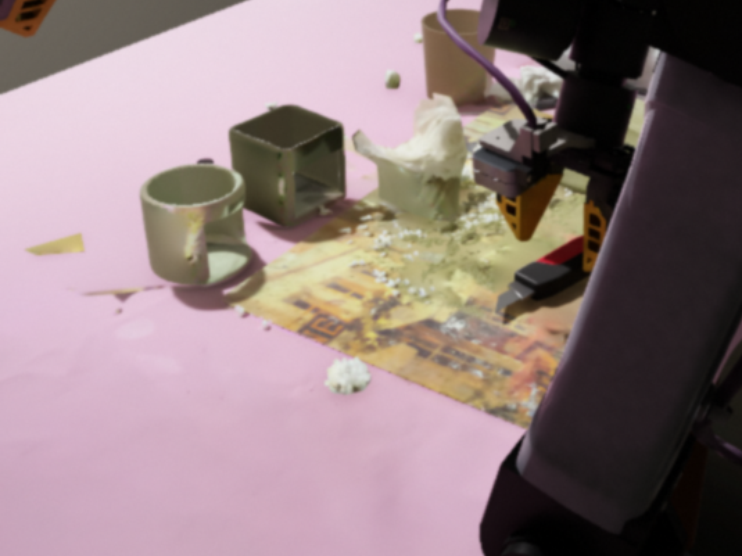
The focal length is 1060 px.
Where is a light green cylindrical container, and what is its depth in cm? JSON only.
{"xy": [201, 194], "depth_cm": 87.4}
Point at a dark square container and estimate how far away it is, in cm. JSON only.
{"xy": [308, 160], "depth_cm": 90.4}
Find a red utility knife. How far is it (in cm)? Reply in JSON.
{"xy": [544, 275], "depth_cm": 81.7}
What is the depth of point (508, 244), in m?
0.890
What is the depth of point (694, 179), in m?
0.336
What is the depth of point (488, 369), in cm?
74.0
